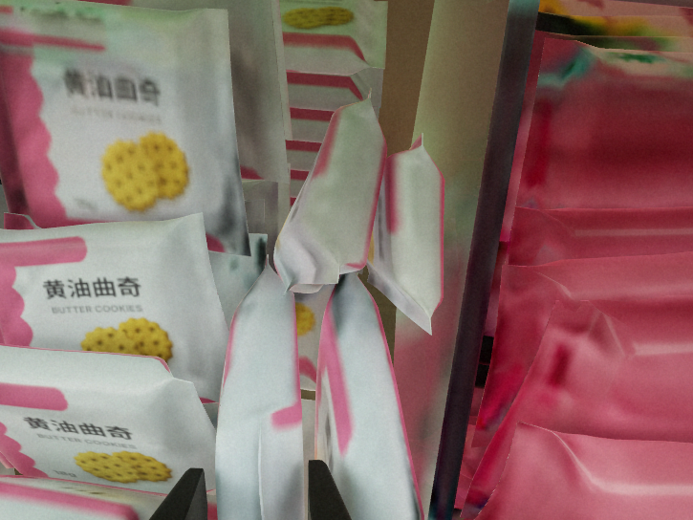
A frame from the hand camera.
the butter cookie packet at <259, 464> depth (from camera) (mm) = 110
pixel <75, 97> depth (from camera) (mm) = 141
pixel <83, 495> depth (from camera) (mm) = 129
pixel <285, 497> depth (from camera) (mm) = 119
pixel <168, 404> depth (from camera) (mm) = 128
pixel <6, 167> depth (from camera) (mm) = 157
